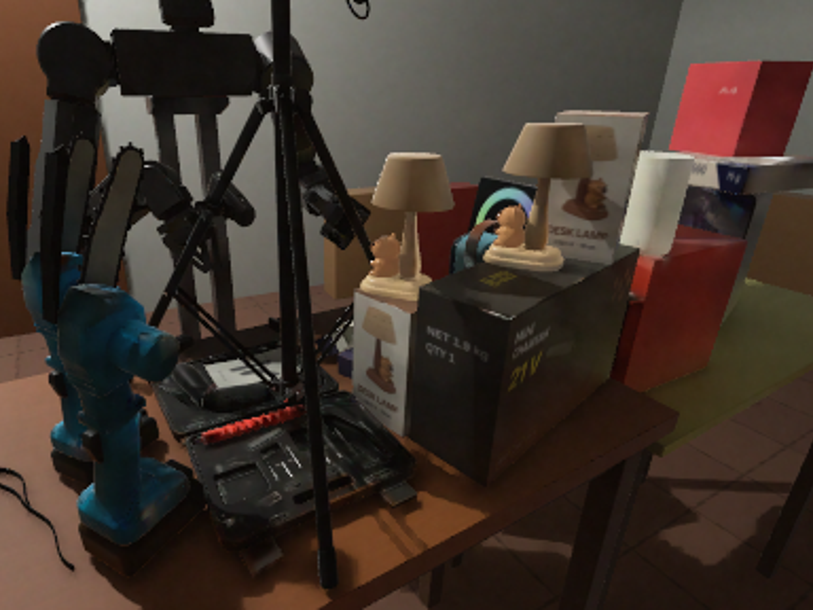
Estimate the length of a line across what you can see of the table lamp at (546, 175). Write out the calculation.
Actual span ≈ 17.6 cm
Opposite edges: (525, 268), (559, 122)
Apparent span = √((559 - 525)² + (268 - 122)²) = 150 px
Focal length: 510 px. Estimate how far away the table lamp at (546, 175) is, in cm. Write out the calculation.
Distance from the camera = focal length · actual span / apparent span = 510 · 17.6 / 150 = 59.8 cm
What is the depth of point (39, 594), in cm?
47.3
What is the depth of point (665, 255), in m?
0.804
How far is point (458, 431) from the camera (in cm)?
60.8
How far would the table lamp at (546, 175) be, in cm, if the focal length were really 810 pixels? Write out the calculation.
Distance from the camera = focal length · actual span / apparent span = 810 · 17.6 / 150 = 95.0 cm
